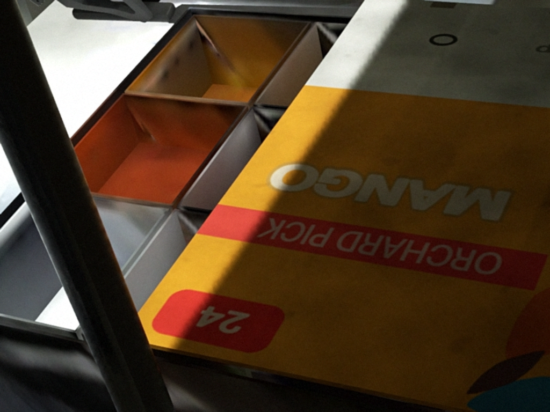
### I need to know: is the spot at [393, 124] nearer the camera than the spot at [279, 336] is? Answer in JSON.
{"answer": false}

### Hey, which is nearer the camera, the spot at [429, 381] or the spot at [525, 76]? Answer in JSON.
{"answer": "spot at [429, 381]"}

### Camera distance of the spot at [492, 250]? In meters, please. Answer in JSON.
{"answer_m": 0.540}

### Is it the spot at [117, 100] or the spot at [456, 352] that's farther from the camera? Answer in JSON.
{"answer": "spot at [117, 100]"}

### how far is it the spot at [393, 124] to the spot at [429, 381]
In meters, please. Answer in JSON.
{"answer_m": 0.201}

